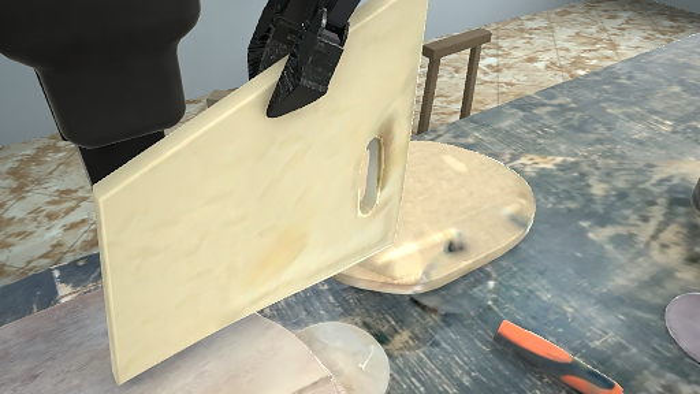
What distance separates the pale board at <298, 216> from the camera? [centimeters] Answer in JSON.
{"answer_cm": 49.8}

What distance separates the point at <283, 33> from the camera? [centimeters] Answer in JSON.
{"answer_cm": 41.7}

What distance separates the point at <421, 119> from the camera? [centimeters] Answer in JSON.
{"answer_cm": 225.3}

